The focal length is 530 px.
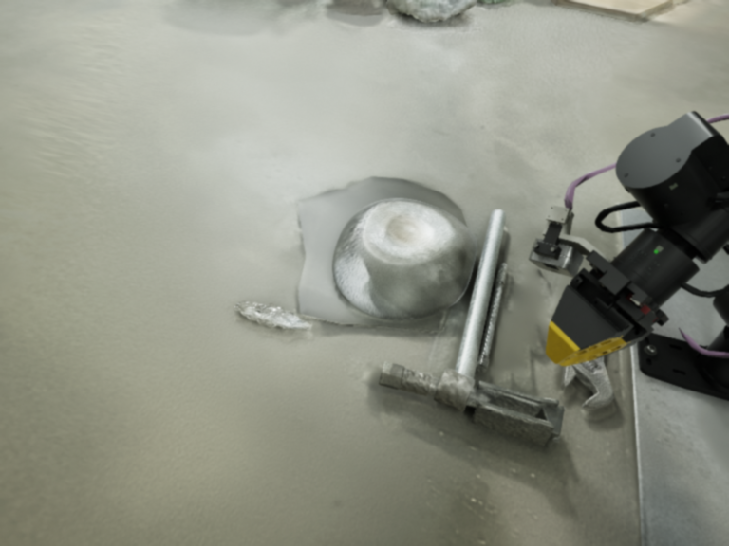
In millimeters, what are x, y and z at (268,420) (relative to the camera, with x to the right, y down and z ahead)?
(-103, 158, 570)

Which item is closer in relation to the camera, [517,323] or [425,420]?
[425,420]

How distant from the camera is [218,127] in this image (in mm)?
997

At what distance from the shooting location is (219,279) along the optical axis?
715 millimetres

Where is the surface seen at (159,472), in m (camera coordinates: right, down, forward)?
(-0.200, 0.196, 0.521)

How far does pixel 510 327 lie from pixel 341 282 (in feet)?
0.746

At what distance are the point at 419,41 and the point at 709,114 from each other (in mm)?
704

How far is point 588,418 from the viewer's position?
601mm

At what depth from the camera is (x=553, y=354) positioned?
0.492m

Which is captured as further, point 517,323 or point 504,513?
point 517,323

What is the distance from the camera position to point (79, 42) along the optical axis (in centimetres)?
122.3

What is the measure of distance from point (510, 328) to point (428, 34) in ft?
3.338

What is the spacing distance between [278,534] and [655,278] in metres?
0.404

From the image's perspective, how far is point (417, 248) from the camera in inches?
27.95

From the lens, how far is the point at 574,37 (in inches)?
58.48

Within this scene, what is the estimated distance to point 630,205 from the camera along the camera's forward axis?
457 millimetres

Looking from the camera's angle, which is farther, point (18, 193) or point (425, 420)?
point (18, 193)
